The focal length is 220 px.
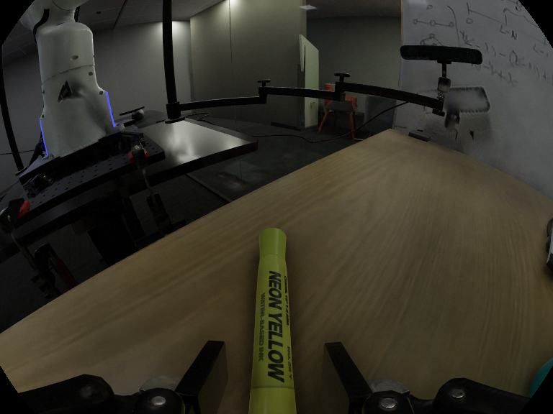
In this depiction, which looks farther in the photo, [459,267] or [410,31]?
[410,31]

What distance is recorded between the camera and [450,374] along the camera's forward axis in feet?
0.213

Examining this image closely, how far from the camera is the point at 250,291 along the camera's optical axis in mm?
123

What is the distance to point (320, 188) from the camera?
225 mm

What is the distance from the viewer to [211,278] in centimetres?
13.0

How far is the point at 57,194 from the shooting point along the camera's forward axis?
0.197 metres

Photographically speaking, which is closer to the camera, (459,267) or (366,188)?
(459,267)

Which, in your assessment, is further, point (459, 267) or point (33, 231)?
point (33, 231)

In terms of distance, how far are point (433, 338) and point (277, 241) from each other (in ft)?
0.374

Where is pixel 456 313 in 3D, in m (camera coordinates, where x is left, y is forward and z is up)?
(-0.115, 0.095, -0.068)

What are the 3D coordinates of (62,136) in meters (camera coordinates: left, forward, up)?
(0.349, 0.222, 0.114)

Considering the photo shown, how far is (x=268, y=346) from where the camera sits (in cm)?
7.9

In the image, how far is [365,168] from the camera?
270 mm

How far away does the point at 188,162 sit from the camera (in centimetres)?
28.1

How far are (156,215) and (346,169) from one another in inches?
9.82

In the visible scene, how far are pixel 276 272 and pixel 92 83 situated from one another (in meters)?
0.423

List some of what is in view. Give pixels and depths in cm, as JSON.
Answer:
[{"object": "highlighter", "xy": [269, 340], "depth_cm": 8.1}]

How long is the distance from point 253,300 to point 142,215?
65.01 inches
